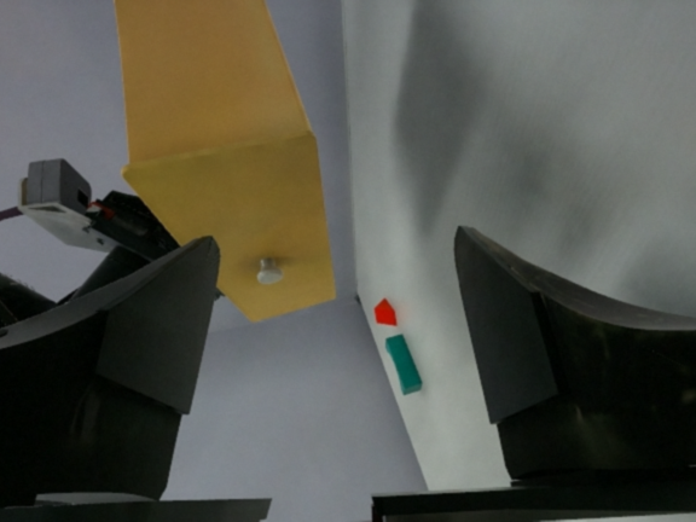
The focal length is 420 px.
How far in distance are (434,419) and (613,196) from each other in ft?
1.393

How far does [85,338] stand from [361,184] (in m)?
0.540

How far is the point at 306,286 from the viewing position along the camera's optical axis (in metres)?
0.282

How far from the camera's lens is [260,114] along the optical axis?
158mm

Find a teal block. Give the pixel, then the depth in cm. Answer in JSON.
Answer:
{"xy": [407, 386], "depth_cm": 52.7}

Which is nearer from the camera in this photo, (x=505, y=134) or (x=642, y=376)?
(x=642, y=376)

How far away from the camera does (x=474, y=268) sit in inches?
5.01

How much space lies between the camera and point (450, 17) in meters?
0.249

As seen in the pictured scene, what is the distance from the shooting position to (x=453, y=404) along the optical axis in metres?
0.424

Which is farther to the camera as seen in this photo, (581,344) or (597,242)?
(597,242)

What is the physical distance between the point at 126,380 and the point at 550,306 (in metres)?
0.094

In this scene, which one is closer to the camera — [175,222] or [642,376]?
[642,376]

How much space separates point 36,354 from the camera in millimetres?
73

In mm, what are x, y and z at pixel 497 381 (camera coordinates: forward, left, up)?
(114, -42, -34)

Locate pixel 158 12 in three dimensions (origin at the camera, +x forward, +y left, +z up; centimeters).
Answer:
(18.0, 7.9, 10.4)

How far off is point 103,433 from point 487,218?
0.757ft

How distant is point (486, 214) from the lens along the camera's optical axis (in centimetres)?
26.2

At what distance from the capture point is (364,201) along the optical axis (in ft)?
2.024
